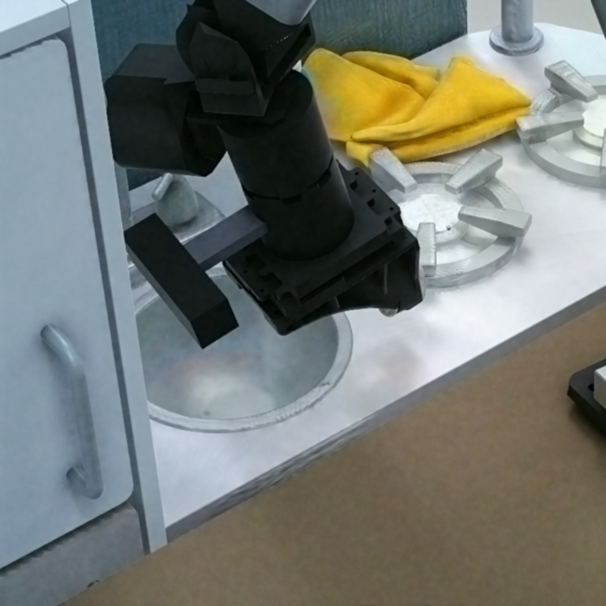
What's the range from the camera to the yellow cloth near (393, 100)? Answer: 1.45 m.
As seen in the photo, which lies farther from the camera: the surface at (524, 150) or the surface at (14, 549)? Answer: The surface at (524, 150).
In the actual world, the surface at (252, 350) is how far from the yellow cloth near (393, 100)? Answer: 0.23 m.
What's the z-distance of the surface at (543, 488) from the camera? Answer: 1.04 m.
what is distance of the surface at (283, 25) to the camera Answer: 1.03 m.
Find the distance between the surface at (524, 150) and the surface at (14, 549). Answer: 0.54 m.
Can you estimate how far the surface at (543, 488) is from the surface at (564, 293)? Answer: 0.30 m.
